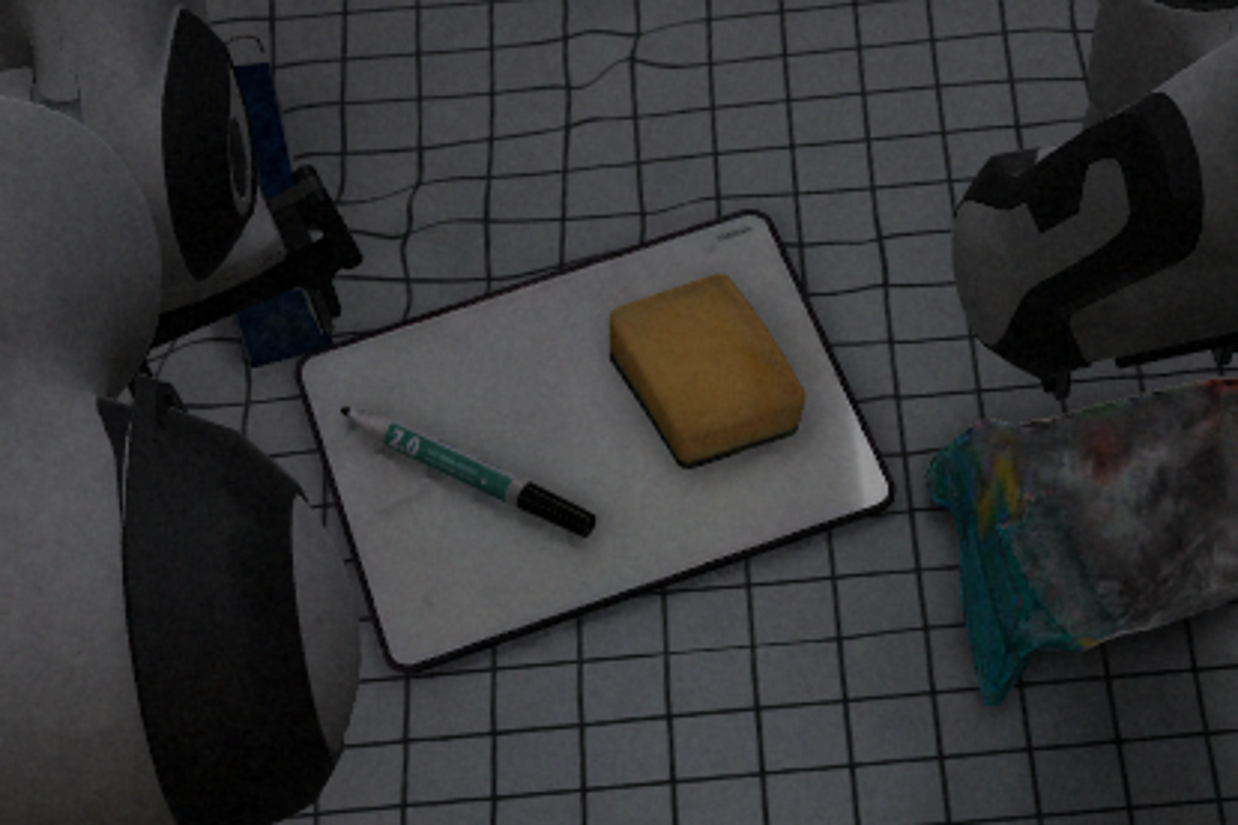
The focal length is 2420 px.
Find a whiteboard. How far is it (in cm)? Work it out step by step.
Location: (417, 542)
Endpoints: (341, 519), (834, 355)
Span in pixels = √((834 − 341)² + (519 − 355)²) = 520 px
Actual span ≈ 30.3 cm
Distance = focal length × actual span ÷ span in pixels = 2420 × 30.3 ÷ 520 = 141.0 cm
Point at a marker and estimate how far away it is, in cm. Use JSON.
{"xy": [417, 443], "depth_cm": 139.3}
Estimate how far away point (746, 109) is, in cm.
153.6
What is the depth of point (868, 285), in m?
1.463
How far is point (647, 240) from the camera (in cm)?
148.4
